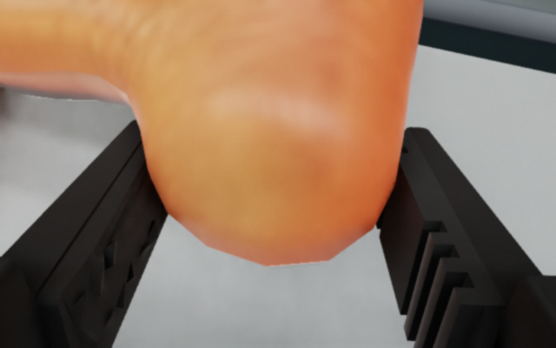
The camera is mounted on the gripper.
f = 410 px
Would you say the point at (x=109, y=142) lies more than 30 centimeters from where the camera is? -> No.
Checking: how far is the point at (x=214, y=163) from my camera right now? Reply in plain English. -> Seen from the camera, the point at (x=214, y=163) lies at a depth of 4.3 centimeters.
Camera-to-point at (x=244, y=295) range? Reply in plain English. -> The z-distance from the camera to the point at (x=244, y=295) is 13.6 centimeters.
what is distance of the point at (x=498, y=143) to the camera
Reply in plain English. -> In this image, the depth of the point at (x=498, y=143) is roughly 14.3 centimeters.
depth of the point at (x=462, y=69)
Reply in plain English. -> The point at (x=462, y=69) lies at roughly 15.2 centimeters from the camera.
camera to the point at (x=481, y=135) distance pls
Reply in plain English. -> The point at (x=481, y=135) is at a depth of 14.4 centimeters.
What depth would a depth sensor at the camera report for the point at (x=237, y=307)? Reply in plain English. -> The distance from the camera to the point at (x=237, y=307) is 13.5 centimeters.
